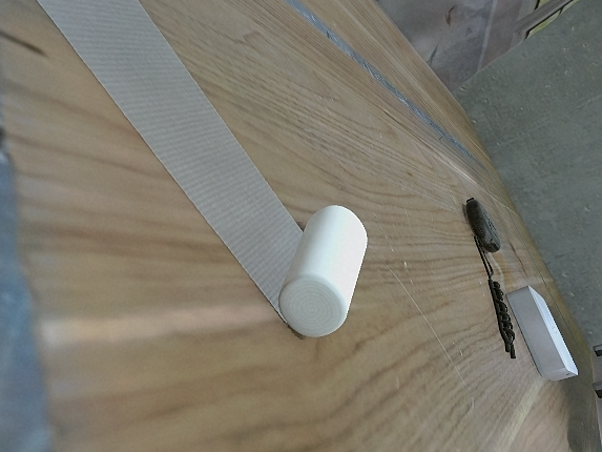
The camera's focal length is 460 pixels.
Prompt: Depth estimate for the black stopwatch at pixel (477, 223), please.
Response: 53.3 cm.

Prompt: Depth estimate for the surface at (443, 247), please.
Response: 40.1 cm.

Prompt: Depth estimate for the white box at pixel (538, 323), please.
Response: 50.0 cm.

